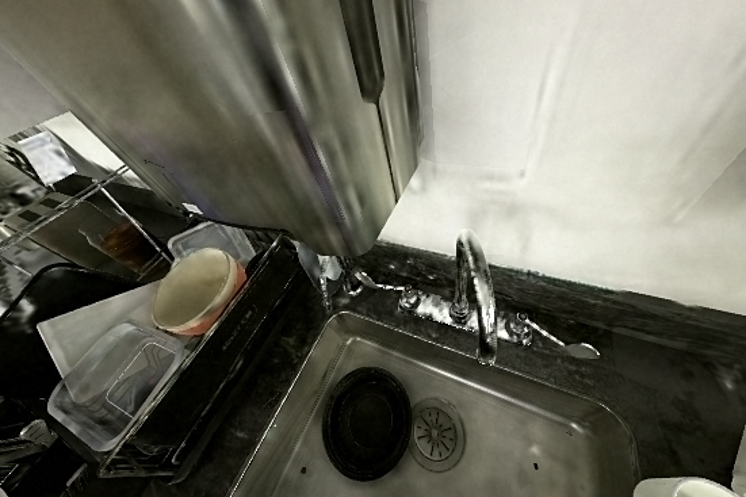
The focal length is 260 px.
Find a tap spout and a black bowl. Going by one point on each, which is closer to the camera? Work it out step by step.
Tap spout: at (488, 339), depth: about 24.2 cm
Black bowl: at (368, 442), depth: about 52.4 cm
Comparison: 24.2 < 52.4
Closer to the camera: tap spout
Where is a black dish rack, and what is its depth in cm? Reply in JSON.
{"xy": [232, 344], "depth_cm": 45.7}
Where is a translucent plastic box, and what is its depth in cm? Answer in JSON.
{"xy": [111, 381], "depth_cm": 44.7}
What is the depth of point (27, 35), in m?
0.164
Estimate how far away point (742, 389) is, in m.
0.369
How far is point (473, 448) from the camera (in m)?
0.492
